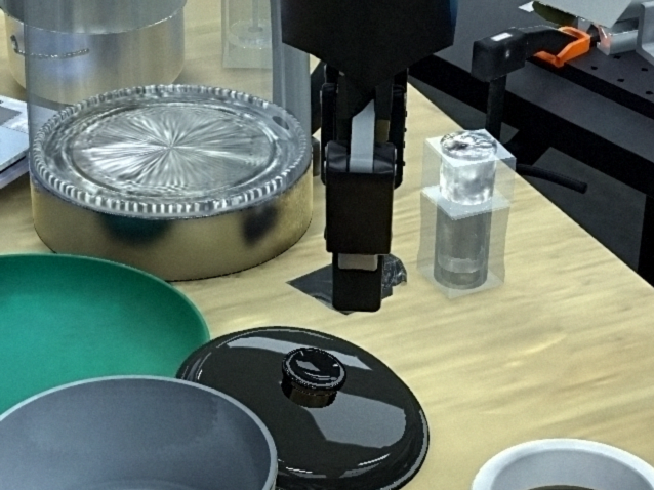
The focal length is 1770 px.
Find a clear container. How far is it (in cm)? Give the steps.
Position in the image: (477, 180)
Opposite edges: (461, 296), (470, 130)
Size in pixels = √((470 - 461)² + (296 - 130)²) = 166 px
Actual size ≈ 8.9 cm
Depth = focal length × actual size / size in pixels = 1770 × 8.9 / 166 = 94.9 cm
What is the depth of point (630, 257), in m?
2.564
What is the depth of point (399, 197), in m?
1.038
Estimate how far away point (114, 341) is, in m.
0.892
